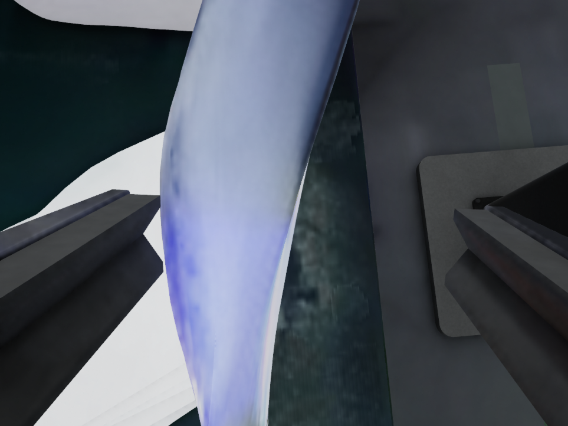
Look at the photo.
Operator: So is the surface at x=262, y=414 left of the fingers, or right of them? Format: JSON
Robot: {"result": "left"}
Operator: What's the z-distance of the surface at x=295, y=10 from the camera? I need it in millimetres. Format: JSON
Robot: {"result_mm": 124}
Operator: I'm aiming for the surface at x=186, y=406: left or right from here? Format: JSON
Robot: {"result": "left"}
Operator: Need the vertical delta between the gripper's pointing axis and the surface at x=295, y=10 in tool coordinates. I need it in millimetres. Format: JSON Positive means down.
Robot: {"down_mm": -56}
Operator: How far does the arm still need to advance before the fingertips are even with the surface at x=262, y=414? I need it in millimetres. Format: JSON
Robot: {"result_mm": 7}
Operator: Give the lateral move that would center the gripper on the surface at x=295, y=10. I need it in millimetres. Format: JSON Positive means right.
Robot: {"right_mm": -3}
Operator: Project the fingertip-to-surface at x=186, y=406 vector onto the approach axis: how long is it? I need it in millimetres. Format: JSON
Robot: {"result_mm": 134}
